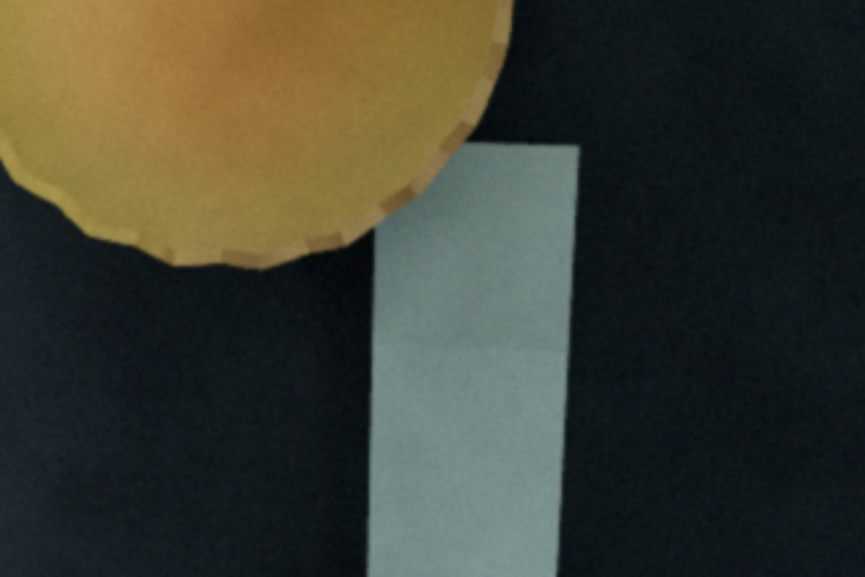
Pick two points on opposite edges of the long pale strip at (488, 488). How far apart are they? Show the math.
Physical size: about 1.9 cm
Edges: (369, 484), (561, 492)
Apparent size = sqrt((561 - 369)^2 + (492 - 484)^2) = 192 px
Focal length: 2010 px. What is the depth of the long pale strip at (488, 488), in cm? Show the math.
Distance from the camera = focal length * physical size / apparent size = 2010 * 1.9 / 192 = 19.9 cm
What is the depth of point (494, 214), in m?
0.186
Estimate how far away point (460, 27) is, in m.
0.173
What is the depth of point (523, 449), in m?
0.192
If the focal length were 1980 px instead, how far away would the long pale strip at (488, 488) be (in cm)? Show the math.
Distance from the camera = focal length * physical size / apparent size = 1980 * 1.9 / 192 = 19.6 cm
